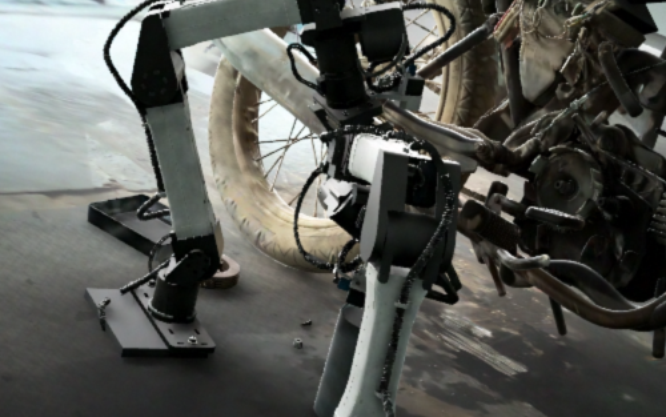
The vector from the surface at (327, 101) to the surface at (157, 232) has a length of 1.8 ft.
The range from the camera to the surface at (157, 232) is 8.3 ft.
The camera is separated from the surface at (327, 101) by 6.9 ft.
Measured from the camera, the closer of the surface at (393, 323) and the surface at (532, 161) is the surface at (393, 323).
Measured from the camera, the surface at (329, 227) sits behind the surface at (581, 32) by 1.1 ft.
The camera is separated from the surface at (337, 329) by 6.7 ft.
